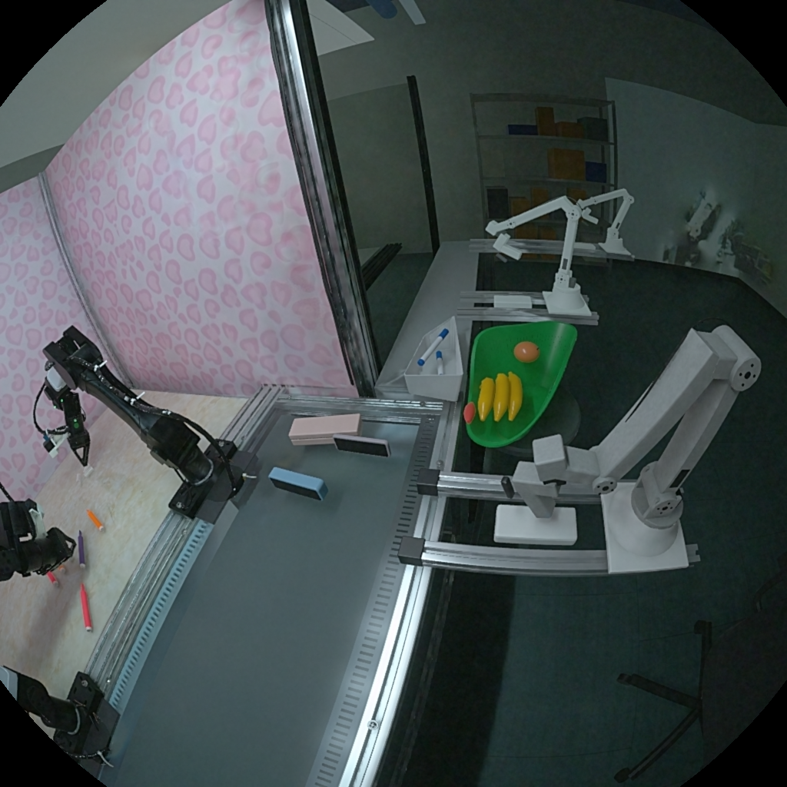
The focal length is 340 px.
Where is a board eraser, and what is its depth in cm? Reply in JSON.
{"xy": [342, 440], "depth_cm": 60.7}
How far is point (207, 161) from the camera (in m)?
0.495
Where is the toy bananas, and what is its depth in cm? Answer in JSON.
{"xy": [510, 393], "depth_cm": 63.4}
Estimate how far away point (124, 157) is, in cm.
49.5
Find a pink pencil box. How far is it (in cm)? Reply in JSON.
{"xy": [302, 426], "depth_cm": 65.7}
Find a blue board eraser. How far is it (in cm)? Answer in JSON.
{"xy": [312, 489], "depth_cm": 52.7}
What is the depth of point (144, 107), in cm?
41.0
